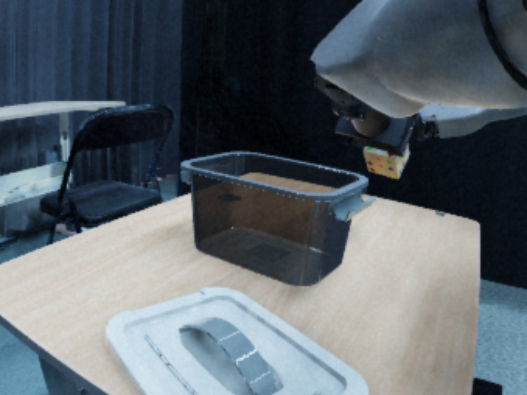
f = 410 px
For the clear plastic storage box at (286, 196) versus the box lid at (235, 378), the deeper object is the clear plastic storage box.
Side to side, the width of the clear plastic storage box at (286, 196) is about 217 millimeters.
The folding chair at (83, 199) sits 1318 millimeters from the camera.
